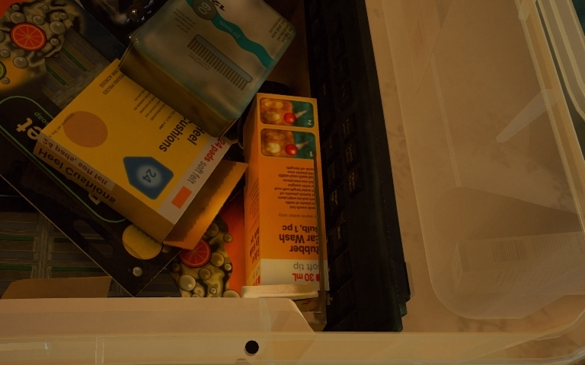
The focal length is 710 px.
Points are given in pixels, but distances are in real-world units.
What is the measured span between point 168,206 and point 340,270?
10.9 centimetres

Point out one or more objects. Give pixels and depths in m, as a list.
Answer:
- orange carton (284, 217): 0.421 m
- small yellow box (125, 144): 0.413 m
- pack (202, 40): 0.445 m

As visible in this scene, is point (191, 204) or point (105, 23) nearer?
point (191, 204)

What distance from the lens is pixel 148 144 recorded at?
0.421 metres

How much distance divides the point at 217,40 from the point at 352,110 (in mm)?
97

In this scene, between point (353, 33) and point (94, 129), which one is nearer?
point (94, 129)

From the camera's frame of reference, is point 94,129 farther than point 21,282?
Yes

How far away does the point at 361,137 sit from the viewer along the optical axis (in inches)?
16.87

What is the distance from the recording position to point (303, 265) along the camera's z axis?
411mm

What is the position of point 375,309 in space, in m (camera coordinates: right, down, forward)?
(0.045, 0.070, 0.386)

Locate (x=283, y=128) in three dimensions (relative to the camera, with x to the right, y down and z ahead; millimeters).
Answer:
(-6, -34, 447)

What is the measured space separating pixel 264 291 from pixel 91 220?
10.8 cm

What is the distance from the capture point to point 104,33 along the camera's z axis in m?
0.478

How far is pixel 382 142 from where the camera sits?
0.431m

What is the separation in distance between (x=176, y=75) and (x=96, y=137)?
0.197 feet

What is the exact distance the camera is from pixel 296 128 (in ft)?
1.477

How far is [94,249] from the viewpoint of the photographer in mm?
398

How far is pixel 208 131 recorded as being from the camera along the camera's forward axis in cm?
44.5
